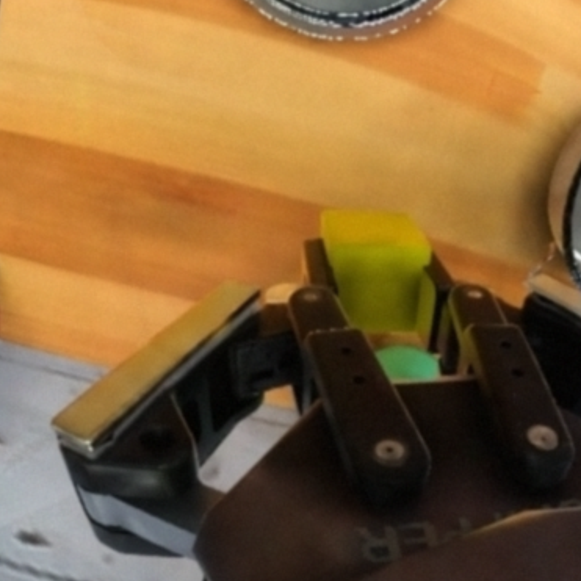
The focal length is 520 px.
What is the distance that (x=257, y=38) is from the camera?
18.1 centimetres

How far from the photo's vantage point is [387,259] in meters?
0.145

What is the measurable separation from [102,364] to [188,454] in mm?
192

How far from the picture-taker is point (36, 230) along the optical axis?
0.215 metres

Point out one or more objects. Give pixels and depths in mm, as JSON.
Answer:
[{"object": "yellow cube", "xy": [368, 245], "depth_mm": 143}]

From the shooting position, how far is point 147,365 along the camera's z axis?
9.3 cm

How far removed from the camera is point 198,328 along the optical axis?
0.105 metres

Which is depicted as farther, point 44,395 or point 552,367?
point 44,395

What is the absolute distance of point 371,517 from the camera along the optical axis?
6.9cm

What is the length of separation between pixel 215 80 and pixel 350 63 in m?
0.052

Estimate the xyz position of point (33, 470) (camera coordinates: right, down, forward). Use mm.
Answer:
(-105, 74, 187)

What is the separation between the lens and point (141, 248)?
22.2 centimetres

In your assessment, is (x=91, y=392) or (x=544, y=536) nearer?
(x=544, y=536)

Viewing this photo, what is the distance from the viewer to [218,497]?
8.1cm

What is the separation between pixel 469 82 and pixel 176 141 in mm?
121

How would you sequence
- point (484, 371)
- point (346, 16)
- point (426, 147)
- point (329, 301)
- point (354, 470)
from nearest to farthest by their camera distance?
1. point (354, 470)
2. point (484, 371)
3. point (329, 301)
4. point (346, 16)
5. point (426, 147)

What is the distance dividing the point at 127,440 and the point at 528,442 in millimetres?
64

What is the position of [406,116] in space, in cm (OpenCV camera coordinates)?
(4.7, -7.0, 19.8)
